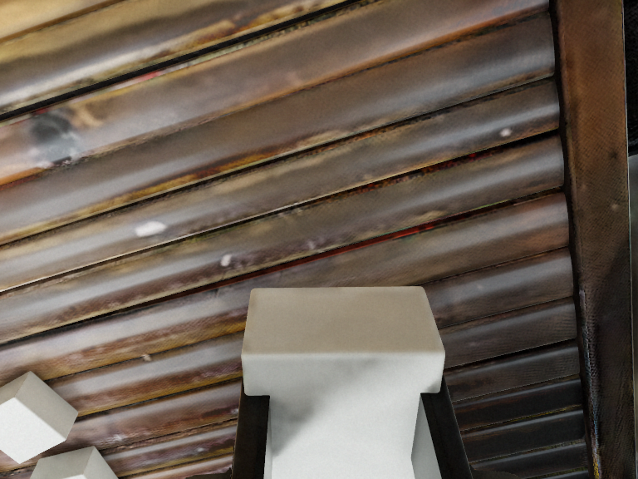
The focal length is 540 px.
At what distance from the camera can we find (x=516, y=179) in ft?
1.020

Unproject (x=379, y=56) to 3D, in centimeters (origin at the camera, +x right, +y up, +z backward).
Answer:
(3.1, 9.3, -27.6)

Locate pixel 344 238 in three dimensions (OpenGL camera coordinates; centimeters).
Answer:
(1.5, 0.1, -32.6)

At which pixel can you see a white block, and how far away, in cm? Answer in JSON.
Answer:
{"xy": [31, 413], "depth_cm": 35.0}

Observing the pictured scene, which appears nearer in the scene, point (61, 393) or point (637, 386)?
point (61, 393)

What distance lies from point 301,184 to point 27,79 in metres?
0.153

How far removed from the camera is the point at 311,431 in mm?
128

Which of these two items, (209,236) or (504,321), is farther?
(504,321)

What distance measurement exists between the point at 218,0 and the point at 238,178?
0.305 ft

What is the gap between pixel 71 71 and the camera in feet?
0.892

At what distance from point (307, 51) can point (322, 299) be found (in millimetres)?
177

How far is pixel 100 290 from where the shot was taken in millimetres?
336

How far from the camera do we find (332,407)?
0.124 m

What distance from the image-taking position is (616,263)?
33.3 cm

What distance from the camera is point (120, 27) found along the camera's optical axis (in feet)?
0.864

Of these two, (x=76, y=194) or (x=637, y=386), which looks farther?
(x=637, y=386)

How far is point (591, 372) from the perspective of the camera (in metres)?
0.373

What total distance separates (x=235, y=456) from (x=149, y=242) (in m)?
0.235
